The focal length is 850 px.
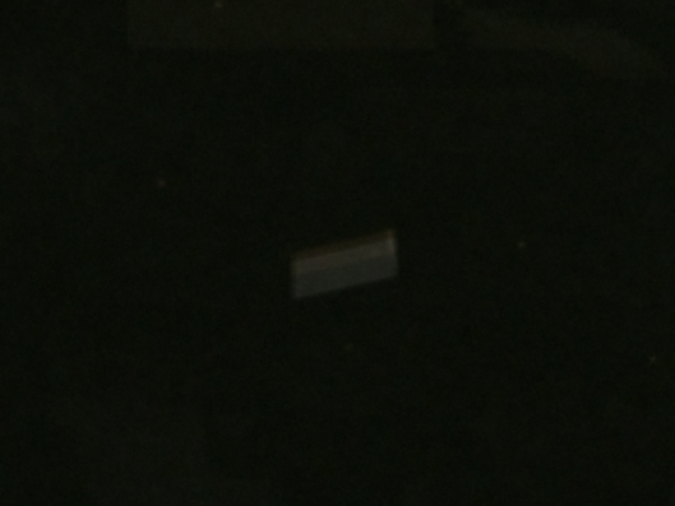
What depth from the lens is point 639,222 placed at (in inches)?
2.17

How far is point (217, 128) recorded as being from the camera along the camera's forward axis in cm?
5.2

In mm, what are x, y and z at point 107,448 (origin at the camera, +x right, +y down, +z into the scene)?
(-17, 15, 61)

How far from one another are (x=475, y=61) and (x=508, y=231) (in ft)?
0.038

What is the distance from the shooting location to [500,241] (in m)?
0.055

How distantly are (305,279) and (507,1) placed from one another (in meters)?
0.022

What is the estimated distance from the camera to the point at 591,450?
0.204ft

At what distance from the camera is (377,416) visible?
6.0cm

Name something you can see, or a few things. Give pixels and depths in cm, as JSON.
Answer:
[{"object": "black phone", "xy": [95, 68], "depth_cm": 5.0}]

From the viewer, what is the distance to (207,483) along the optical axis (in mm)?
62

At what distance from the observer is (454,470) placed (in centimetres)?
6.2

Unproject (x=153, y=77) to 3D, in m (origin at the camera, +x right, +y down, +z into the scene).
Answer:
(-0.011, -0.011, 0.051)

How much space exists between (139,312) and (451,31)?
2.8 centimetres

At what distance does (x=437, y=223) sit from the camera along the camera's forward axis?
0.055m
